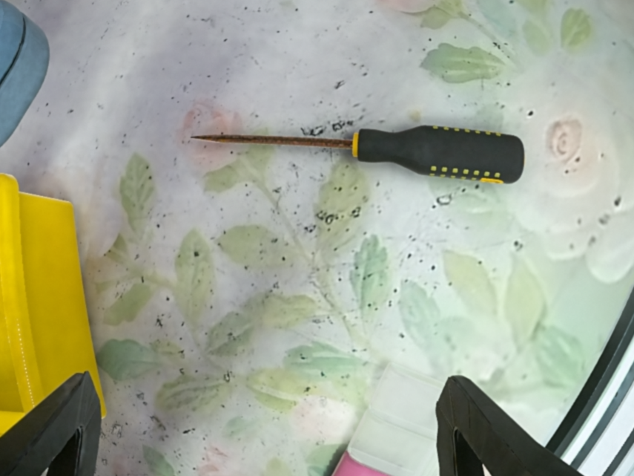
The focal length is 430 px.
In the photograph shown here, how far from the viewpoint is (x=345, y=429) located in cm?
23.8

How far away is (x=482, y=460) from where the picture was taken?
0.258 feet

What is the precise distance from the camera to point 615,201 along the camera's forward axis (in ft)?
0.722

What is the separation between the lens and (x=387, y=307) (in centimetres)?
23.9

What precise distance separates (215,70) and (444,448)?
253 mm

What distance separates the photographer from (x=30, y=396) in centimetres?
18.9

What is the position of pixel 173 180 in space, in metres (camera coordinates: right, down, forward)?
(-0.092, -0.038, 0.264)

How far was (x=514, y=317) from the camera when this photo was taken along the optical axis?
0.227 metres

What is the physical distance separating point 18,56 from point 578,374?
0.310 m

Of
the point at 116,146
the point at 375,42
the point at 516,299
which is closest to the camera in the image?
the point at 516,299

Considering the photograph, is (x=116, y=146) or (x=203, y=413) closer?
(x=203, y=413)

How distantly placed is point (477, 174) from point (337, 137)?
0.277 feet

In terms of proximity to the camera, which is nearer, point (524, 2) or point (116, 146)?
point (524, 2)

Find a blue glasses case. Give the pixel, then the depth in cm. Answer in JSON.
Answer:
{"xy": [6, 60], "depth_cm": 10.0}

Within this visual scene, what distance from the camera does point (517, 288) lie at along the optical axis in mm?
228

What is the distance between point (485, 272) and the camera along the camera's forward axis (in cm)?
23.1

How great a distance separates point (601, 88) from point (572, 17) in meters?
0.052

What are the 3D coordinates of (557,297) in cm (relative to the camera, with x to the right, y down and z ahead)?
(14.1, 3.4, 22.4)

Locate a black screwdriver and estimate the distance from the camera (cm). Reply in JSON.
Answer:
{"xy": [418, 142], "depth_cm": 21.6}
